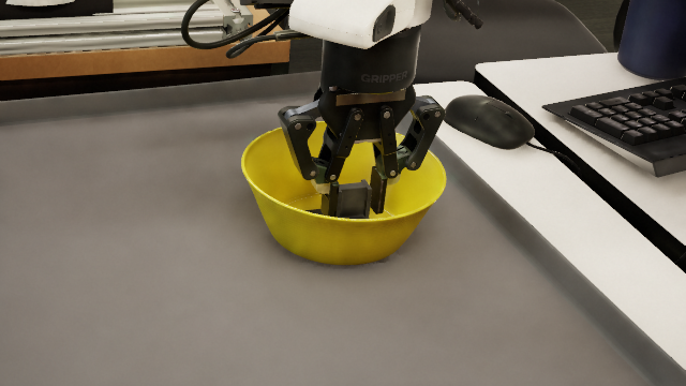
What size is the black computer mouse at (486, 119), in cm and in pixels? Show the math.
Physical span ≈ 10.0 cm
Opposite edges: (450, 101), (529, 140)
Span in pixels = √((529 − 450)² + (140 − 101)²) = 88 px
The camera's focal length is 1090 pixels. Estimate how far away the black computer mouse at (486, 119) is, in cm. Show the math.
Distance = focal length × physical span ÷ span in pixels = 1090 × 10.0 ÷ 88 = 123.9 cm
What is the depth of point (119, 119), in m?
1.13
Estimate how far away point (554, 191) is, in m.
1.08
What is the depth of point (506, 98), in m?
1.25
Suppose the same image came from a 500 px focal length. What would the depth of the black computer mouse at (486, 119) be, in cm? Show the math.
Distance = focal length × physical span ÷ span in pixels = 500 × 10.0 ÷ 88 = 56.8 cm
